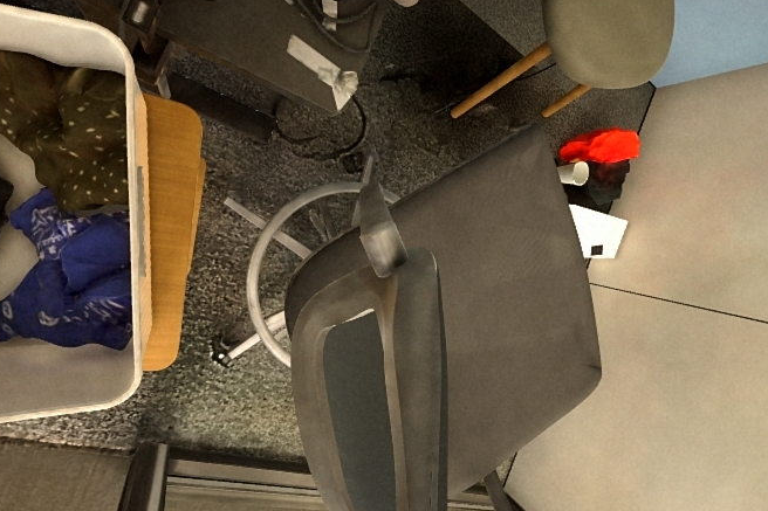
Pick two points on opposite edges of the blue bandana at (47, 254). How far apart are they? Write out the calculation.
True size ≈ 14.3 cm
Edges: (41, 340), (52, 192)
Apparent size = √((52 − 41)² + (340 − 192)²) = 148 px
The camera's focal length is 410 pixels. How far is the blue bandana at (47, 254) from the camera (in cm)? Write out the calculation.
Distance from the camera = focal length × true size / apparent size = 410 × 14.3 / 148 = 39.6 cm
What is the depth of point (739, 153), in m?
1.449
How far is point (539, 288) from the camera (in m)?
0.665
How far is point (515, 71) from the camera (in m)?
1.177
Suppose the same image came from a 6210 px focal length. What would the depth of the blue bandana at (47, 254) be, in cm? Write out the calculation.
Distance from the camera = focal length × true size / apparent size = 6210 × 14.3 / 148 = 600.0 cm
